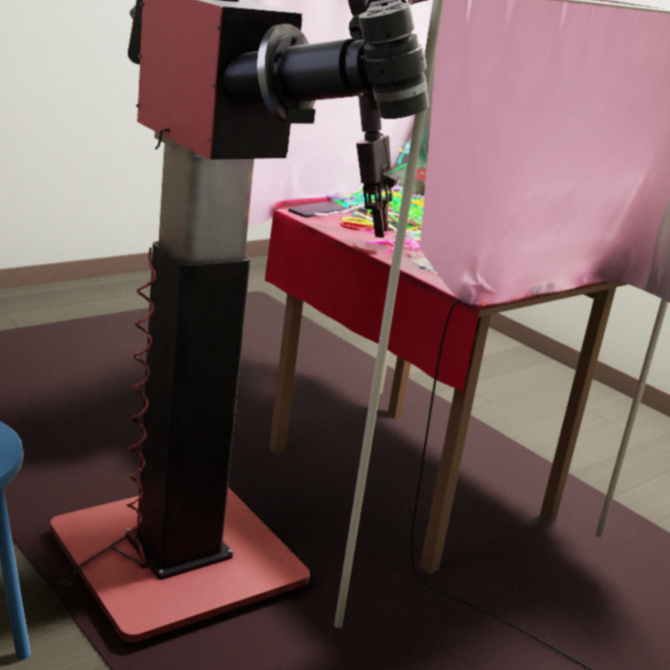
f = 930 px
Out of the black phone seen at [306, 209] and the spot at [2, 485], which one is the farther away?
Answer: the black phone seen at [306, 209]
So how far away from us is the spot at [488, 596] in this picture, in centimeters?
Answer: 226 cm
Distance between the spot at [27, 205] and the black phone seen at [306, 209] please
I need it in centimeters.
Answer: 159 cm
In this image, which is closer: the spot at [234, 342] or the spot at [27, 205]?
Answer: the spot at [234, 342]
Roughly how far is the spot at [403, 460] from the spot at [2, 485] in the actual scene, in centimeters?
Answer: 138 cm
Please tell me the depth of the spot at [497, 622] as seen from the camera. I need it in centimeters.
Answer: 217 cm
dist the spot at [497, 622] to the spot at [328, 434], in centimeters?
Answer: 90 cm
